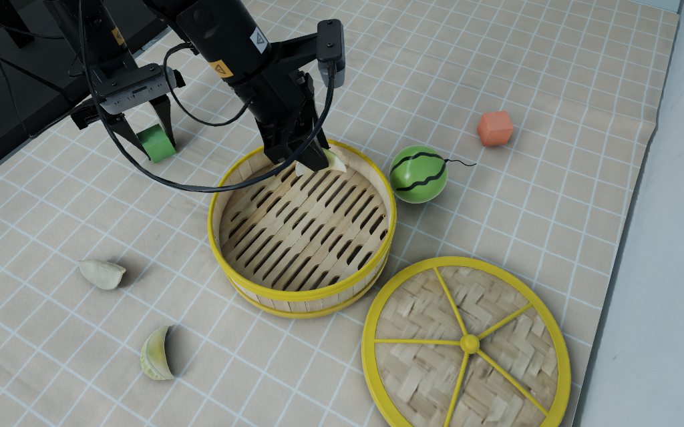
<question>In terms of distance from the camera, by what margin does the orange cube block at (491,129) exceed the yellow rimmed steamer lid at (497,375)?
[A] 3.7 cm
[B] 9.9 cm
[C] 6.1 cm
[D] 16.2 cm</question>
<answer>D</answer>
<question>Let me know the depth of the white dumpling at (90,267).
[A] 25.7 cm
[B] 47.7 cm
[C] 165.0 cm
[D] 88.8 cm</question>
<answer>B</answer>
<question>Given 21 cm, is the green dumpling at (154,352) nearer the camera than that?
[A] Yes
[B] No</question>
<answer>B</answer>
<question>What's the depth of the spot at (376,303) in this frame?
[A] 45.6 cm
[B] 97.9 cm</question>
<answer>A</answer>
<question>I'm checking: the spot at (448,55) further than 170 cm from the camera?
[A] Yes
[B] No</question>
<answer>B</answer>
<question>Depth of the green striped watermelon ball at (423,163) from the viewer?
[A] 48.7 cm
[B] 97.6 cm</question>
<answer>A</answer>
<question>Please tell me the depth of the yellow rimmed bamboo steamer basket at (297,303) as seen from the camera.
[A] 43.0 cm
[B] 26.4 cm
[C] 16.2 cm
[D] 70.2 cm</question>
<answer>A</answer>
